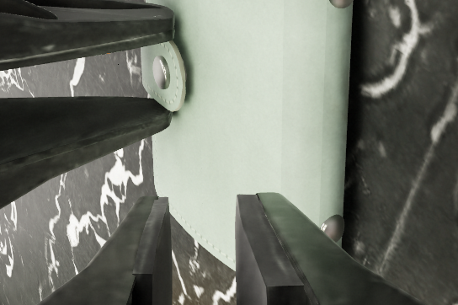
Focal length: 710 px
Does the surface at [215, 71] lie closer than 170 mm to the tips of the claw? Yes.
